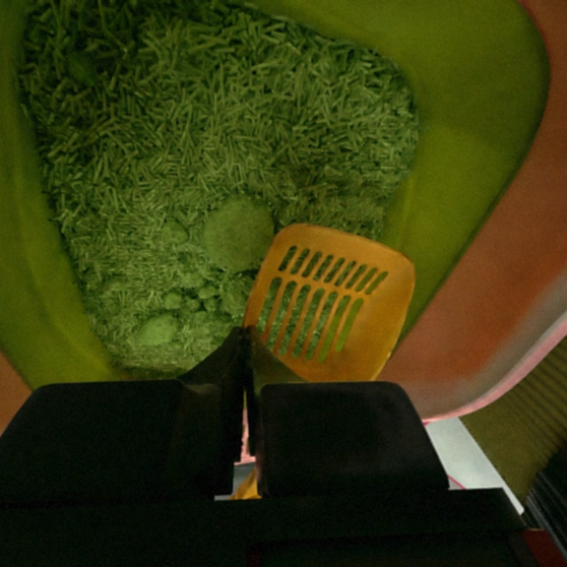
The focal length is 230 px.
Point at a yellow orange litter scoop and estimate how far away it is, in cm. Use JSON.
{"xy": [365, 338], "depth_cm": 17.2}
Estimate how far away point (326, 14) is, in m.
0.112
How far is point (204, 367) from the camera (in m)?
0.080
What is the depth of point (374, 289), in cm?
16.3
